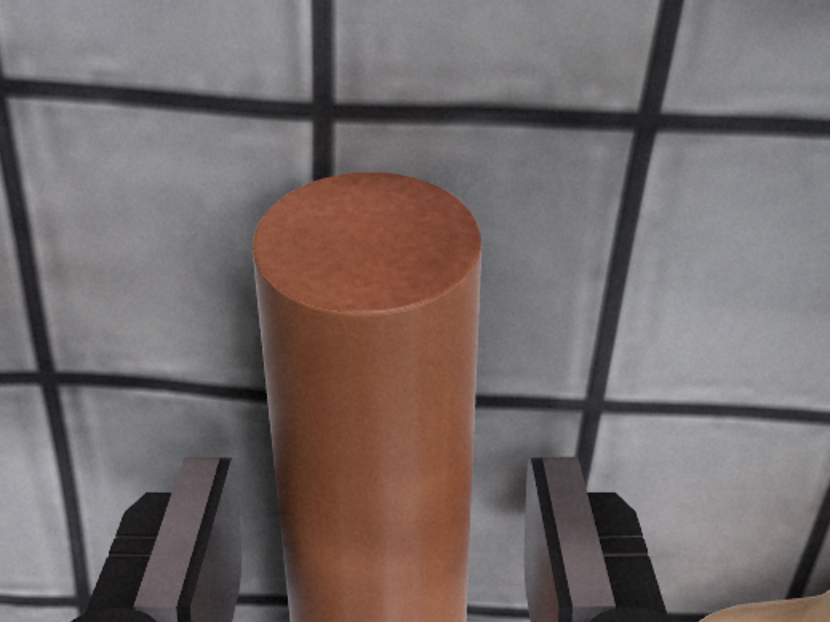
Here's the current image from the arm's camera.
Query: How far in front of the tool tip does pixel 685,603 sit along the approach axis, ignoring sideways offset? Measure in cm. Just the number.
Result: 1.8
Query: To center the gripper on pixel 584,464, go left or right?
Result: right
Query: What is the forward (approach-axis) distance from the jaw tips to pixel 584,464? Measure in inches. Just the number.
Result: 0.4
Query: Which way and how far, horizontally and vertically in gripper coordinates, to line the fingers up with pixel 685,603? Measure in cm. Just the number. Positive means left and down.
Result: -4.8, 2.6
